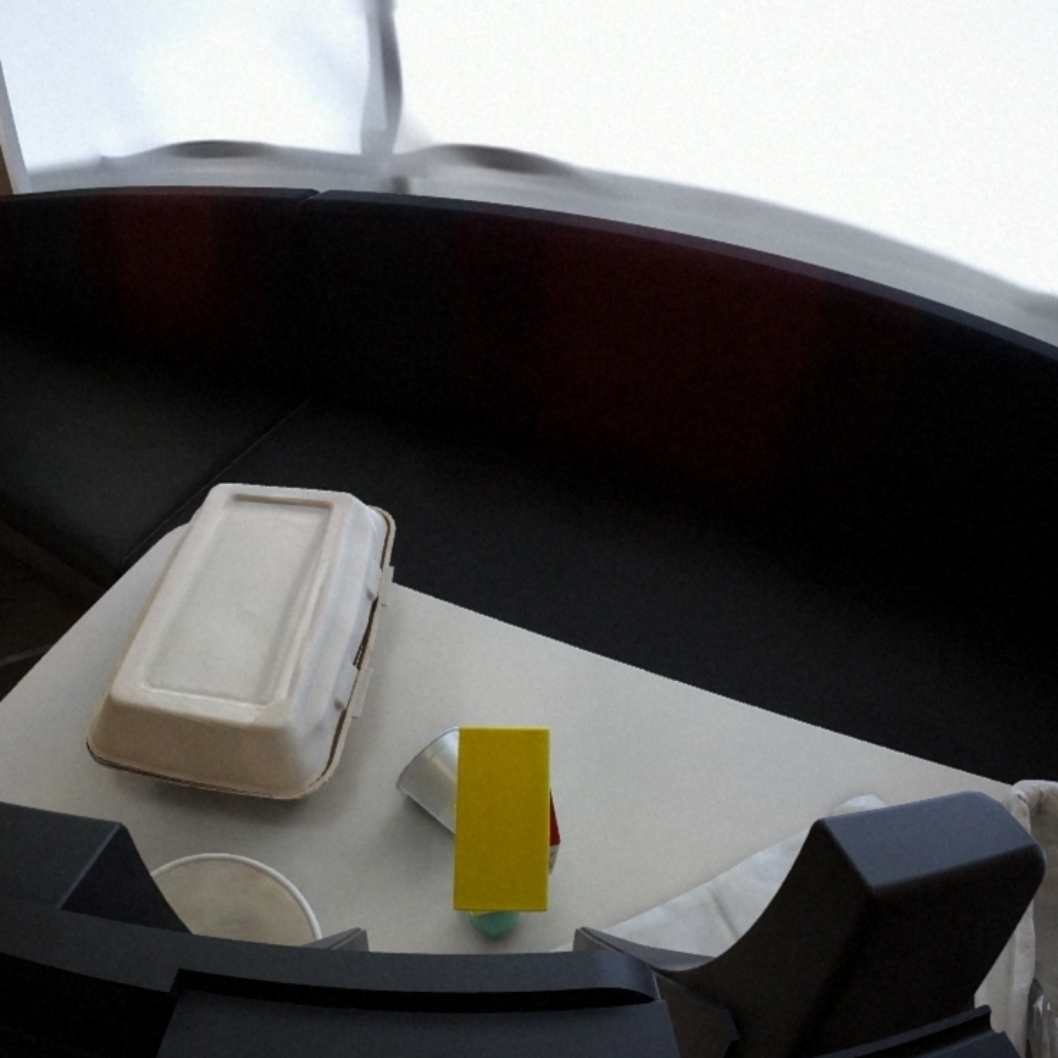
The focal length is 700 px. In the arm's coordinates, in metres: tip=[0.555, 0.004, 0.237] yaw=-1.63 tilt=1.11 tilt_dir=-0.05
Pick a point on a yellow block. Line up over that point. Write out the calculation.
Yellow block: at (501, 772)
Going straight down, the gripper lands at: (477, 1028)
Offset right in the image: about 0.009 m
Offset up in the image: about 0.064 m
Image right, in the arm's axes = (cos(yaw), sin(yaw)) = (cos(-1.63), sin(-1.63)) = (-0.059, -0.998)
Image up, in the arm's axes = (-sin(yaw), cos(yaw)) = (0.998, -0.059)
Move = offset right * image right + offset up * image up = 0.009 * (-0.059, -0.998) + 0.064 * (0.998, -0.059) = (0.063, -0.013) m
Target = tip + move = (0.555, 0.004) + (0.063, -0.013) = (0.618, -0.009) m
Length of the move = sqrt(0.063^2 + (-0.013)^2) = 0.064 m
Lined up to begin with (within 0.02 m)? 0.064 >= 0.02, so no
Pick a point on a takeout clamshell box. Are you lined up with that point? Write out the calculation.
Takeout clamshell box: at (248, 661)
Going straight down, the gripper lands at: (477, 1028)
Offset right in the image: about -0.122 m
Offset up in the image: about 0.178 m
Image right, in the arm's axes = (cos(yaw), sin(yaw)) = (cos(-1.63), sin(-1.63)) = (-0.059, -0.998)
Image up, in the arm's axes = (-sin(yaw), cos(yaw)) = (0.998, -0.059)
Move = offset right * image right + offset up * image up = -0.122 * (-0.059, -0.998) + 0.178 * (0.998, -0.059) = (0.185, 0.111) m
Target = tip + move = (0.555, 0.004) + (0.185, 0.111) = (0.740, 0.115) m
Length of the move = sqrt(0.185^2 + 0.111^2) = 0.216 m
Lined up (within 0.02 m)? 0.216 >= 0.02, so no
